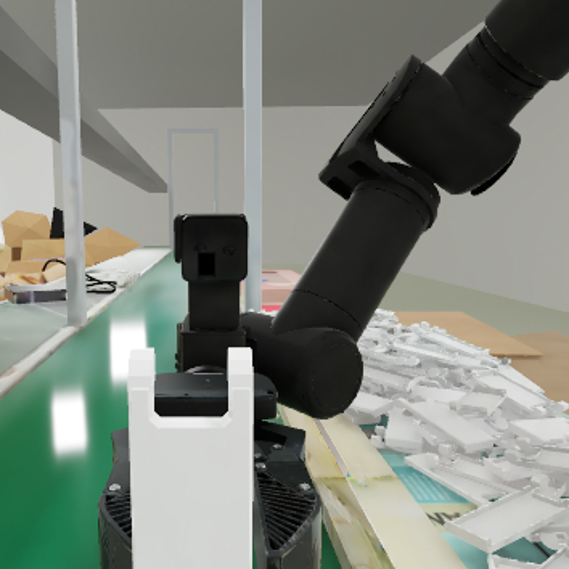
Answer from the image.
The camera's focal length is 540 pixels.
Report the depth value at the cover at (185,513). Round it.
The cover at (185,513) sits about 0.16 meters away.
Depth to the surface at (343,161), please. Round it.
I'd estimate 0.52 meters.
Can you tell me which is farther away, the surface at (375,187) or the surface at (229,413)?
The surface at (375,187).
